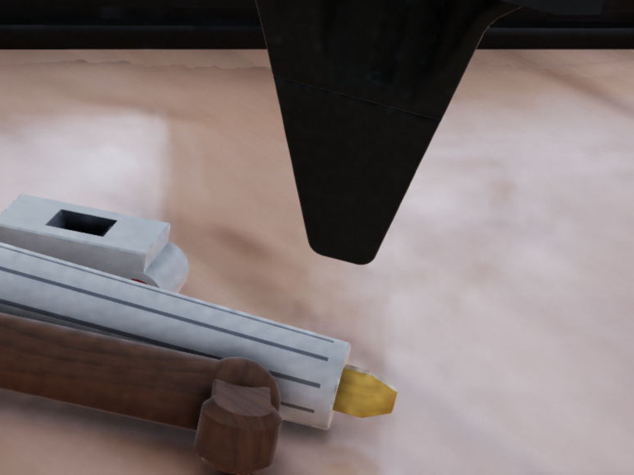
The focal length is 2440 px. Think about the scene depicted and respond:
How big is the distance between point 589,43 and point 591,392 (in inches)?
12.27

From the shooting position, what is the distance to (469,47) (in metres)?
0.385

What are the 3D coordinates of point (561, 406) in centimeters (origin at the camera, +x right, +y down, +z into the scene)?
(4.8, 3.3, 47.9)

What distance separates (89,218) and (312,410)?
7.9 centimetres

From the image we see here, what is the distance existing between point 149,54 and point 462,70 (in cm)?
31.6

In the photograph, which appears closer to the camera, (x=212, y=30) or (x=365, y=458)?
(x=365, y=458)

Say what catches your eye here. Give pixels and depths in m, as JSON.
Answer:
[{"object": "brown rafter", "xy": [111, 369], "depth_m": 0.427}]

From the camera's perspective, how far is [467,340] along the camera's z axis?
1.663 feet

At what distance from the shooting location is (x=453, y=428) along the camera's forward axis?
460mm

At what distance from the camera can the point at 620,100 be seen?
2.389ft

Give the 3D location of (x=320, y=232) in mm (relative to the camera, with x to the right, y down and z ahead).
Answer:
(1, -1, 416)

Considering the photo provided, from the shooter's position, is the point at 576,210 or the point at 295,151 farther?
the point at 576,210

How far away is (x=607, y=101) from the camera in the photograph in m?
0.724

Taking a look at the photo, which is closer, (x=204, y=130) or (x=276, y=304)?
(x=276, y=304)

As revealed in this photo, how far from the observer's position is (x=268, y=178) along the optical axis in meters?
0.596

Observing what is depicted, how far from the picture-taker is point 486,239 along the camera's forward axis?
1.889ft

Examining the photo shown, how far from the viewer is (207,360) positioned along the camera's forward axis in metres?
0.431

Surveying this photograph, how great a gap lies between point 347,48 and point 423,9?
14 millimetres
